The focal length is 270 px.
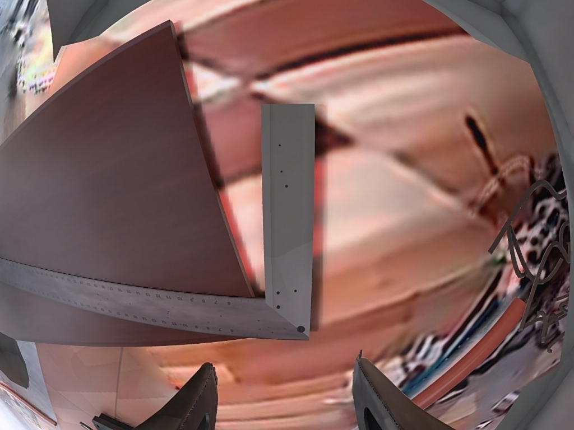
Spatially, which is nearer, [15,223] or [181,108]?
[181,108]

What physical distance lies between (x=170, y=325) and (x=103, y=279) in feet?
0.238

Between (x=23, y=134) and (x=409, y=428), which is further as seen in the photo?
(x=23, y=134)

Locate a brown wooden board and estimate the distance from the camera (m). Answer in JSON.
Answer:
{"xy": [129, 180], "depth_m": 0.174}

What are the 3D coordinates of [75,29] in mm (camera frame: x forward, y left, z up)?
(10, 12, 11)

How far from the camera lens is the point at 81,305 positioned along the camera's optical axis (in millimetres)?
206

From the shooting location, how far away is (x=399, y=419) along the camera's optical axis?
5.1 centimetres

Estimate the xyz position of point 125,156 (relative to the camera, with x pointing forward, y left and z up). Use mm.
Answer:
(170, 116, 42)

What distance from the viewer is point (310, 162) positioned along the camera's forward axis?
16.2cm

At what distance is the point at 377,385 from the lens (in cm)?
6.9

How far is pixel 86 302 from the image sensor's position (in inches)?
8.04

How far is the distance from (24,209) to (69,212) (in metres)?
0.082

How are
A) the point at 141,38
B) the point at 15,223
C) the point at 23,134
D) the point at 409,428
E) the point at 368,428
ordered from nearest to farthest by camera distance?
the point at 409,428
the point at 368,428
the point at 141,38
the point at 23,134
the point at 15,223

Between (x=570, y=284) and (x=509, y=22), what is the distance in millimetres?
18

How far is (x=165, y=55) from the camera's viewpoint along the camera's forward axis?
0.496 ft

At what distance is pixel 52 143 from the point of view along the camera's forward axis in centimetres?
17.0

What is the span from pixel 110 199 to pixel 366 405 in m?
0.208

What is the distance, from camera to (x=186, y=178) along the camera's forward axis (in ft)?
0.564
